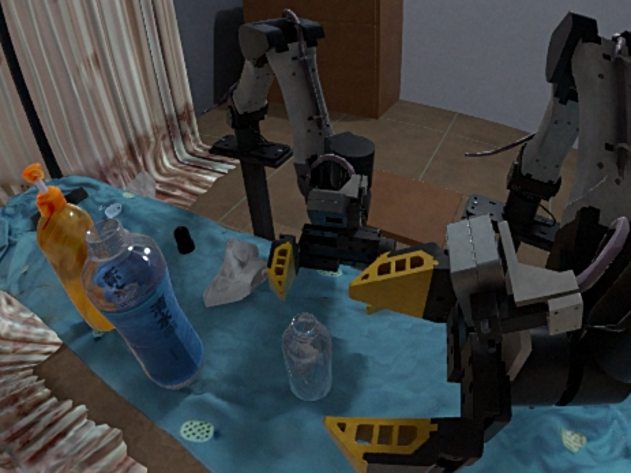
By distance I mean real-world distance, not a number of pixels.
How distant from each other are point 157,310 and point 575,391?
35.6 centimetres

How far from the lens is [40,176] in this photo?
1.090ft

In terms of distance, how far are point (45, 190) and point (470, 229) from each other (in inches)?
17.92

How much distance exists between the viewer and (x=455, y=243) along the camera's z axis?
0.535 feet

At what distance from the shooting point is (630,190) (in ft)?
0.69

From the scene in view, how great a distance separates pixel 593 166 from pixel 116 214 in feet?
2.66

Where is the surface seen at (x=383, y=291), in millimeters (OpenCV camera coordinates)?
(48, 38, 256)

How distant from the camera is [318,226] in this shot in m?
0.46

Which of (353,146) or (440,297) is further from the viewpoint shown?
(353,146)

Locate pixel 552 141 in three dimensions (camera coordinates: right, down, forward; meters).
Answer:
(0.318, -0.133, 0.419)

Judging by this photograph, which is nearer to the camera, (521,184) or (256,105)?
(521,184)

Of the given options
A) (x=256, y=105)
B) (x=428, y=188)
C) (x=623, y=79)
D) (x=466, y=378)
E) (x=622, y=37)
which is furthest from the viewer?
(x=428, y=188)

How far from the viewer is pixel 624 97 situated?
0.21 m

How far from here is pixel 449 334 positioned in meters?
0.25

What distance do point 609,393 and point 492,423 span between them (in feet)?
0.32

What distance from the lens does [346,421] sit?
0.18 meters

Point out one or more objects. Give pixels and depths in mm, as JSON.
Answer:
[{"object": "large blue-labeled plastic bottle", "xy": [147, 307], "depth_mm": 323}, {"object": "small clear plastic bottle", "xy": [316, 359], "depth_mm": 353}]

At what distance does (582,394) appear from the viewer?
0.563 feet
